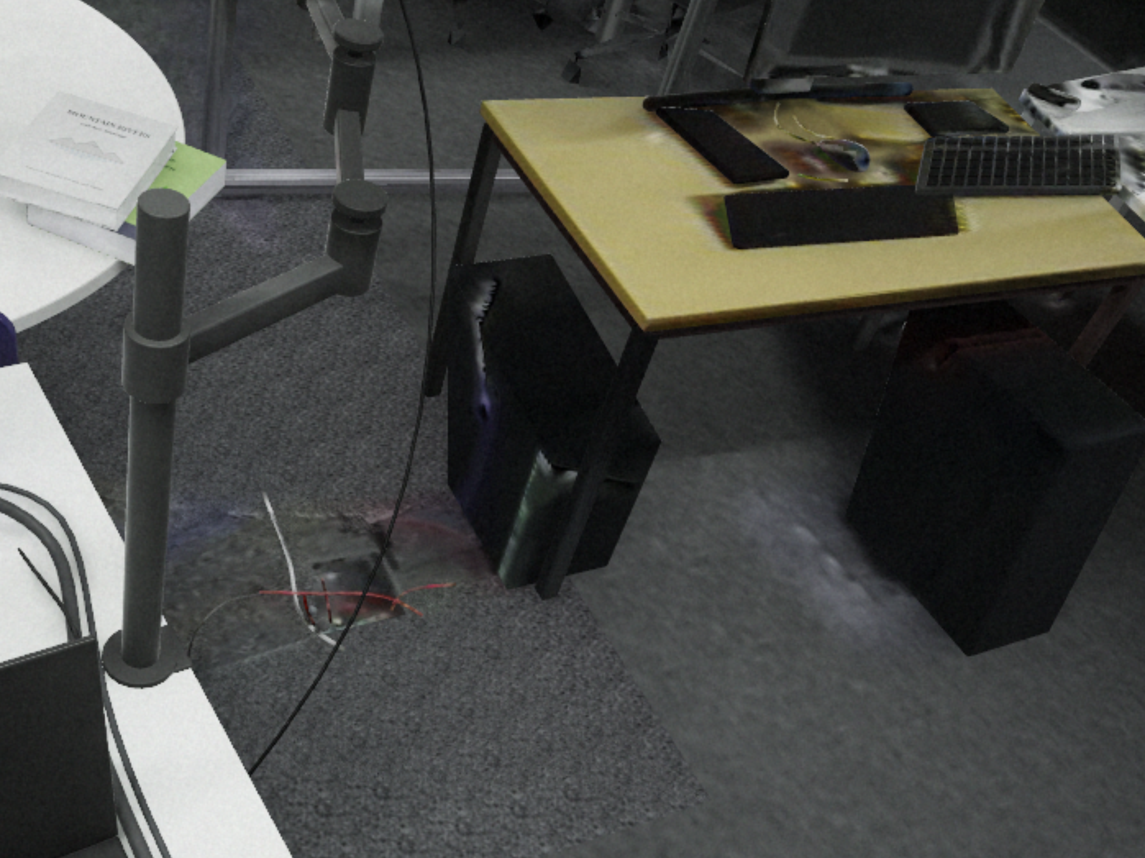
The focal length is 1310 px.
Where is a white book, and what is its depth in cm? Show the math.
Position in the image: (100, 179)
Opposite edges: (15, 139), (153, 181)
Apparent size = sqrt((153 - 15)^2 + (181 - 139)^2) = 144 px
Physical size: about 19.3 cm
Depth = focal length * physical size / apparent size = 1310 * 19.3 / 144 = 175.6 cm
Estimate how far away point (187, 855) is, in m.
1.189
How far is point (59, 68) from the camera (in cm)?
211.8
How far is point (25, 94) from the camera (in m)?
2.046
